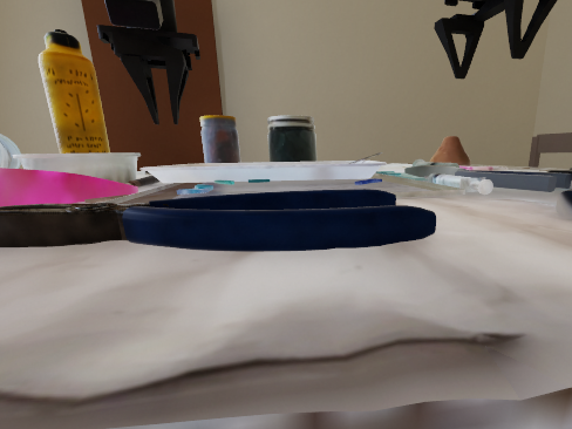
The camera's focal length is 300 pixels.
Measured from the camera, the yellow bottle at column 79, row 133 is 19.2 inches away.
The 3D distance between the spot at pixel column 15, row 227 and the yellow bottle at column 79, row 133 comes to 16.7 inches.
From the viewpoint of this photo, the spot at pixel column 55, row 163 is 13.7 inches away.
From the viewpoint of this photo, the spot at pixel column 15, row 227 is 5.1 inches away.
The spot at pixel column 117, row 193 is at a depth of 11.4 inches.
